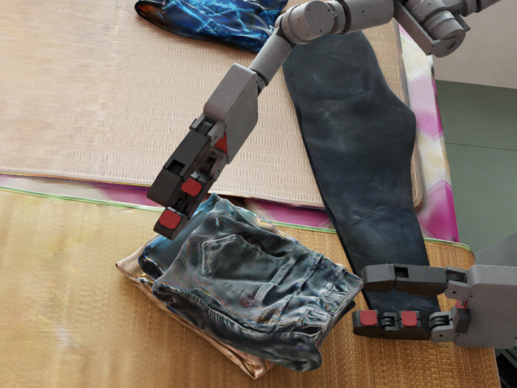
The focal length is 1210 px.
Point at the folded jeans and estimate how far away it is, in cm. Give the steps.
Position in the image: (259, 305)
Edge pixels: (181, 246), (330, 331)
Span in pixels = √((330 − 181)² + (331 − 246)²) = 172 px
True span ≈ 30.6 cm
Distance from the camera = focal length × true span ÷ span in pixels = 1210 × 30.6 ÷ 172 = 215.3 cm
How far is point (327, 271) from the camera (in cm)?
215.7
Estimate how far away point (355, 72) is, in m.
2.777
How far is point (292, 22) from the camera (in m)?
2.220
